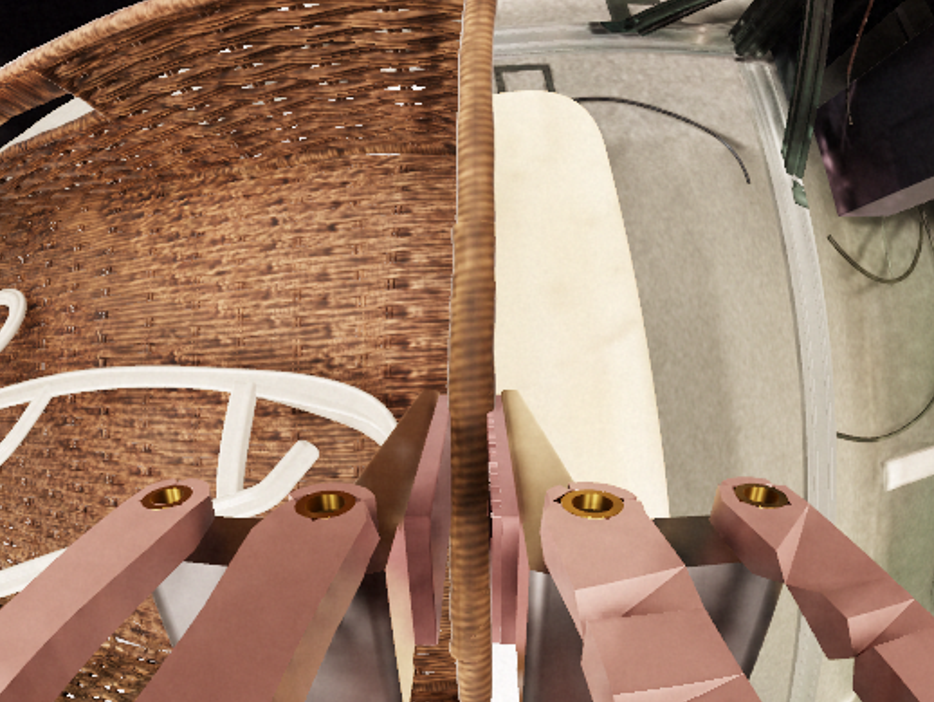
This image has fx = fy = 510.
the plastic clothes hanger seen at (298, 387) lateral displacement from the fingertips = Left by 68 millimeters
